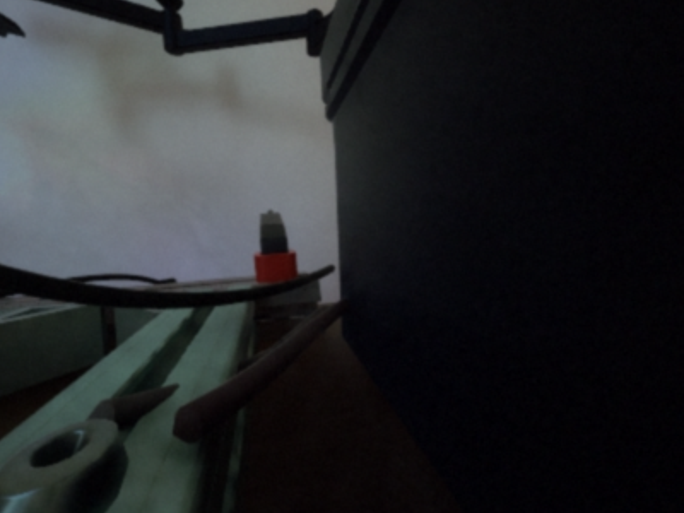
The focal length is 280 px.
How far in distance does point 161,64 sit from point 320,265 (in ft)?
1.57

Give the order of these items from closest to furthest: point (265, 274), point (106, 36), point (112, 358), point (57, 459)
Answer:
point (57, 459) < point (112, 358) < point (265, 274) < point (106, 36)

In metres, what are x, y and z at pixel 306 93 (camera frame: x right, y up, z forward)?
(-0.088, 0.332, 0.595)

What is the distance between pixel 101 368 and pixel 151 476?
0.154 feet

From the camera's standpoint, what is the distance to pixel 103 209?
0.46 metres

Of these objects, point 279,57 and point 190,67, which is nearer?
point 190,67

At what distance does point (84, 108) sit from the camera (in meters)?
0.44

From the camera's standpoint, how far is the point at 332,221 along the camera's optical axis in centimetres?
64.0

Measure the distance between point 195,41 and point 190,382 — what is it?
0.51 meters

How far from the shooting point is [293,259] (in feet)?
0.58

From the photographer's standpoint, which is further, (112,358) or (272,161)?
(272,161)

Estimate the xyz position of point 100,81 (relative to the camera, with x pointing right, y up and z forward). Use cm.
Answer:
(-42.1, 29.5, 44.7)

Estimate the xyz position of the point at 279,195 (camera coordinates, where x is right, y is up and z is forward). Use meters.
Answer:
(-0.145, 0.123, 0.587)

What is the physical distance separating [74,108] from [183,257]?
298 millimetres

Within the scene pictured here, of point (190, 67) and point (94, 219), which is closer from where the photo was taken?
point (94, 219)

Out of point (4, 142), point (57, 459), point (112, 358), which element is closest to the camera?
point (57, 459)

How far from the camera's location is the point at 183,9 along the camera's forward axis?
1.617ft

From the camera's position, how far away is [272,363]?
6.3 centimetres

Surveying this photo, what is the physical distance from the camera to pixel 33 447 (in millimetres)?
25

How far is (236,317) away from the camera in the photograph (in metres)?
0.10

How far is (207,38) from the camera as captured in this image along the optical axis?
1.311 feet

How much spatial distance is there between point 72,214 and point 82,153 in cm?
10.7

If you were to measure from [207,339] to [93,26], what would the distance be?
2.164ft
